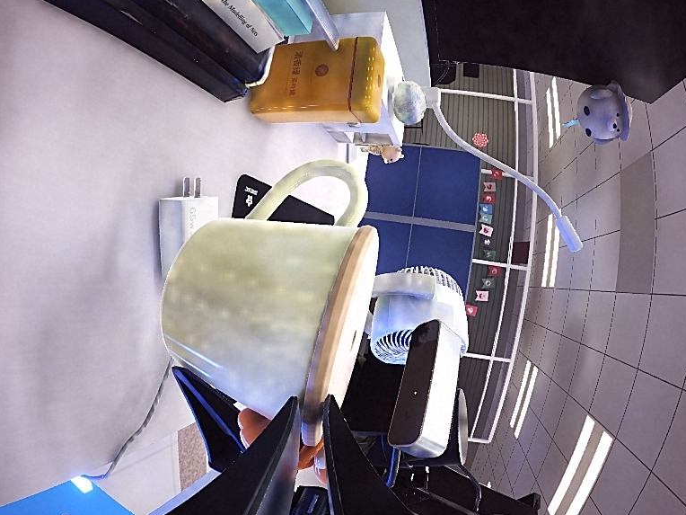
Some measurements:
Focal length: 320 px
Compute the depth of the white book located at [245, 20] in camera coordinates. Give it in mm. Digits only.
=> 187
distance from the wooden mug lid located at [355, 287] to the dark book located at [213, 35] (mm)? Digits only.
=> 205
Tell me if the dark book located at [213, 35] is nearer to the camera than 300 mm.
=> Yes
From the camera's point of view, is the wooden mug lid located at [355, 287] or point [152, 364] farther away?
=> point [152, 364]
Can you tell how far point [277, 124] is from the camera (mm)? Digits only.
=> 368
